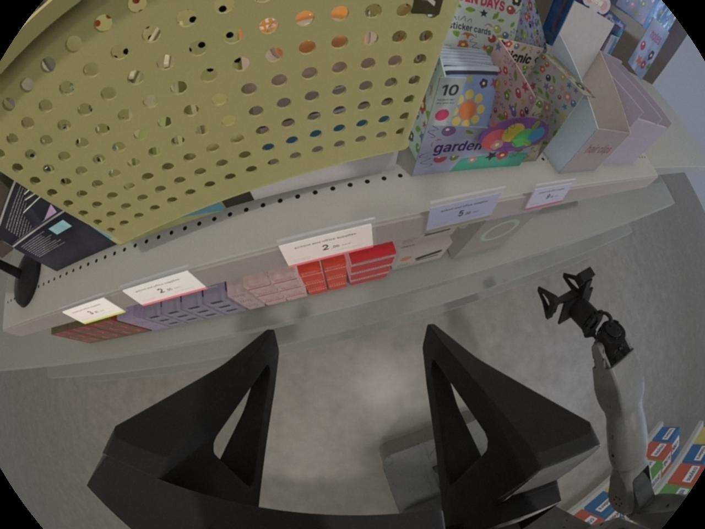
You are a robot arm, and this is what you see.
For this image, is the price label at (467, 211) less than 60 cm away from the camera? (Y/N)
Y.
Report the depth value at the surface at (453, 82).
16 cm.
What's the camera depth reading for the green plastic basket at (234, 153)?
15 cm.
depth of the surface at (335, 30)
10 cm.
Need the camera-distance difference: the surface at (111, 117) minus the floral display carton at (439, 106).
-10 cm.
